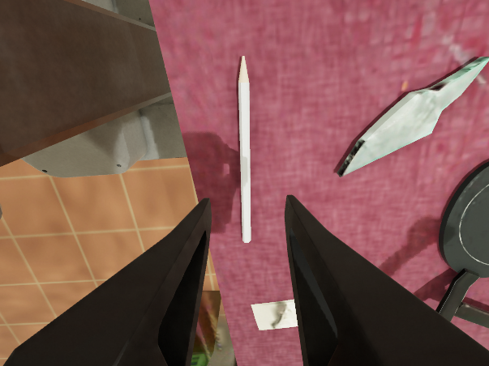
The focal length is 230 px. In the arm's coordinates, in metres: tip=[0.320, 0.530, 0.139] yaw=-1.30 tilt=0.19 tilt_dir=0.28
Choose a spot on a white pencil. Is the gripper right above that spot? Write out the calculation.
White pencil: pixel (246, 159)
Where the gripper would land: (248, 168)
Offset right in the picture ~ -0.001 m
Offset up in the picture ~ 0.008 m
Picture right, in the arm's axes = (cos(yaw), sin(yaw)) = (cos(-1.30), sin(-1.30)) = (0.267, -0.964)
Picture up, in the arm's axes = (-sin(yaw), cos(yaw)) = (0.964, 0.267)
Move = offset right * picture right + offset up * picture up = -0.001 * (0.267, -0.964) + 0.008 * (0.964, 0.267) = (0.007, 0.003) m
Target = tip + move = (0.320, 0.530) + (0.007, 0.003) = (0.327, 0.533) m
Distance to move = sqrt(0.007**2 + 0.003**2) = 0.008 m
Lined up (within 0.02 m)? 0.008 < 0.02, so yes
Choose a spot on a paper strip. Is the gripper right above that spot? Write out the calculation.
Paper strip: pixel (263, 318)
Where the gripper would land: (248, 168)
Offset right in the picture ~ 0.014 m
Offset up in the picture ~ -0.148 m
Picture right, in the arm's axes = (cos(yaw), sin(yaw)) = (cos(-1.30), sin(-1.30)) = (0.267, -0.964)
Picture up, in the arm's axes = (-sin(yaw), cos(yaw)) = (0.964, 0.267)
Move = offset right * picture right + offset up * picture up = 0.014 * (0.267, -0.964) + (-0.148) * (0.964, 0.267) = (-0.139, -0.053) m
Target = tip + move = (0.320, 0.530) + (-0.139, -0.053) = (0.181, 0.477) m
Distance to move = sqrt((-0.139)**2 + (-0.053)**2) = 0.149 m
Lined up (within 0.02 m)? 0.149 >= 0.02, so no
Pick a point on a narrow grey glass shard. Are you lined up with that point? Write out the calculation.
Narrow grey glass shard: pixel (370, 147)
Where the gripper would land: (248, 168)
Offset right in the picture ~ 0.075 m
Offset up in the picture ~ 0.016 m
Picture right, in the arm's axes = (cos(yaw), sin(yaw)) = (cos(-1.30), sin(-1.30)) = (0.267, -0.964)
Picture up, in the arm's axes = (-sin(yaw), cos(yaw)) = (0.964, 0.267)
Move = offset right * picture right + offset up * picture up = 0.075 * (0.267, -0.964) + 0.016 * (0.964, 0.267) = (0.035, -0.068) m
Target = tip + move = (0.320, 0.530) + (0.035, -0.068) = (0.355, 0.462) m
Distance to move = sqrt(0.035**2 + (-0.068)**2) = 0.076 m
Lined up (within 0.02 m)? 0.076 >= 0.02, so no
